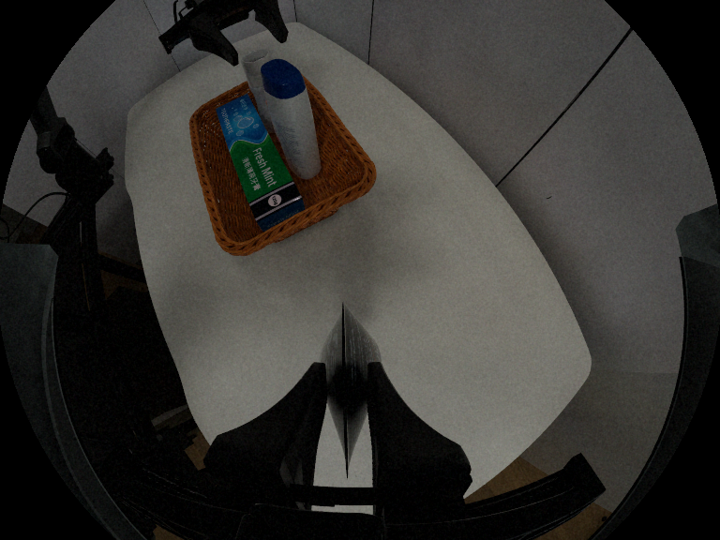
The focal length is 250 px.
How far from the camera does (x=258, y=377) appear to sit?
0.946 feet

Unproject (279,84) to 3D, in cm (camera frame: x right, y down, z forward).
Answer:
(-7.3, -16.8, 17.7)

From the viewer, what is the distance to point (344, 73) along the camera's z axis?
1.381 ft

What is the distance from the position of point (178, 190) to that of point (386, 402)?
464 millimetres

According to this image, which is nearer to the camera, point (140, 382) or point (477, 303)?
point (477, 303)

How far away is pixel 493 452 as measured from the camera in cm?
26.8

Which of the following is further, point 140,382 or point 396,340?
point 140,382

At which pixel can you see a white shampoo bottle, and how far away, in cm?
(288, 117), 21.5 cm

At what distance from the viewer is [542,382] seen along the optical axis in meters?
0.293

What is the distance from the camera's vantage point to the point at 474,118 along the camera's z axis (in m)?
0.323

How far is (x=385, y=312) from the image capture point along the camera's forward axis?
0.313 meters

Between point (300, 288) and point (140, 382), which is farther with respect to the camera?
point (140, 382)

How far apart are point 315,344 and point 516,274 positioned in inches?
12.09

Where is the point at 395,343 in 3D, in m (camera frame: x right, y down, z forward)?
(0.044, 0.093, 0.305)

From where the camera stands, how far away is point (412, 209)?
1.140 ft

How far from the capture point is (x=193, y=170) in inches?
14.06

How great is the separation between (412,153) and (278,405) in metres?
0.395

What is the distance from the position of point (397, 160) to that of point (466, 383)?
344 millimetres

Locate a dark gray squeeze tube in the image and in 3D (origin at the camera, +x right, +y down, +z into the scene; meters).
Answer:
(348, 399), at (-0.005, 0.053, 0.093)
